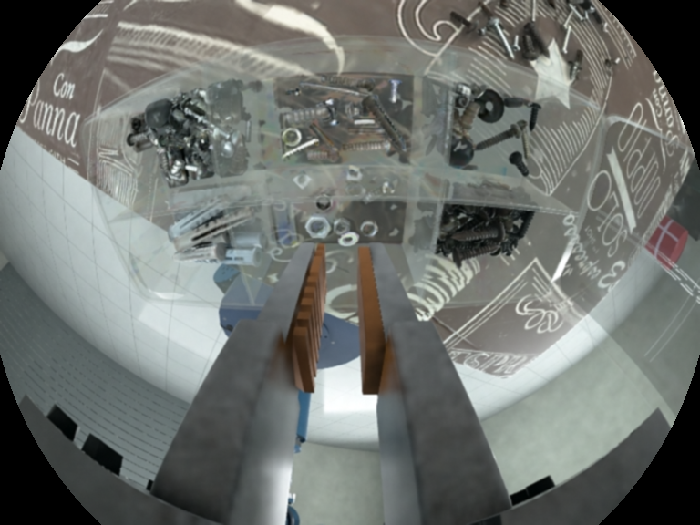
Q: Is the target, point x=190, y=36, left or right of where the fingers are?
A: left
Q: Is the target, point x=392, y=26, left or right of where the fingers are?
A: right
Q: If I'm looking through this camera, how far away is point x=365, y=223?
A: 4.2 inches
Q: How far away does the nut at x=326, y=224 sit from the point where this was shot?
A: 4.1 inches
Q: In the image from the wrist camera, what shift lines the gripper up on the nut at x=326, y=224?
A: left: 0.3 inches / up: 0.0 inches
Q: Work out how far left or right point x=365, y=223 is from the claw.
A: right: 0.4 inches
